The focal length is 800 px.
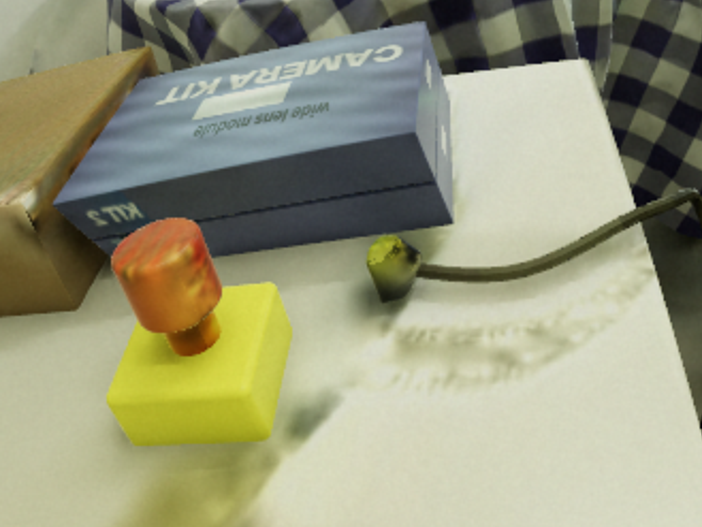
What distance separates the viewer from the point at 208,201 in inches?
16.13

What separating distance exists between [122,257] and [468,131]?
10.39 inches

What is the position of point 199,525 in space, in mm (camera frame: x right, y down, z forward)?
(-62, 103, 302)

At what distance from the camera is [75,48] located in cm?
132.5

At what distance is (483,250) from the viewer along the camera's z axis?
39.8cm

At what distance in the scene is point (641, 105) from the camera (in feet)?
3.313

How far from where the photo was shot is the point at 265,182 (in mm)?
400

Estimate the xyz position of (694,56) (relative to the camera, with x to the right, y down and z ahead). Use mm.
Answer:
(437, -269, 935)

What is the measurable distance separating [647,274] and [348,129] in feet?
0.533

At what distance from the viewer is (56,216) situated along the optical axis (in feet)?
1.393

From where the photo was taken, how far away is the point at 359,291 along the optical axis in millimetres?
395

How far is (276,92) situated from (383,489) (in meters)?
0.245

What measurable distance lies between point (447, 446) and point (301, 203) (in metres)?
0.161

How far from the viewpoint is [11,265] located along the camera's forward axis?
42.3 cm
